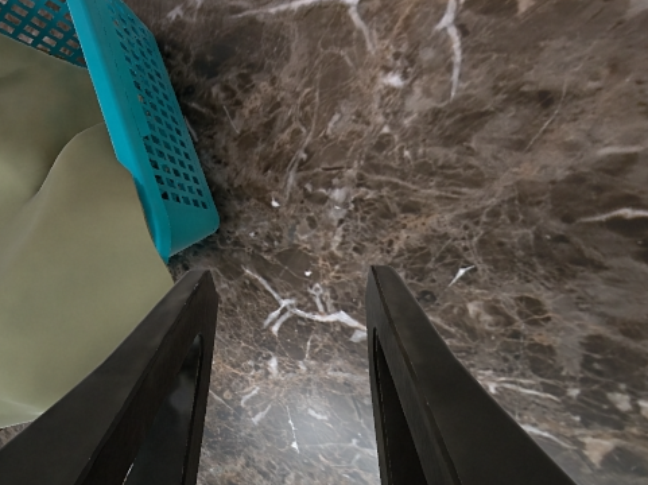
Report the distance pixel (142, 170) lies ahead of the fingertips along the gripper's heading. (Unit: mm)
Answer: 105 millimetres
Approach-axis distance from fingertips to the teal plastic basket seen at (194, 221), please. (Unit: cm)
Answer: 13.1 centimetres
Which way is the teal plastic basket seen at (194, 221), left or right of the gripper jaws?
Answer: left
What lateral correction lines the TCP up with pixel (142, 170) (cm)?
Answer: 8.2 centimetres left
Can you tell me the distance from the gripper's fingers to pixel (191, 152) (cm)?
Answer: 23.7 centimetres
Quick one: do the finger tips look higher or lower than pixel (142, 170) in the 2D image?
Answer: lower
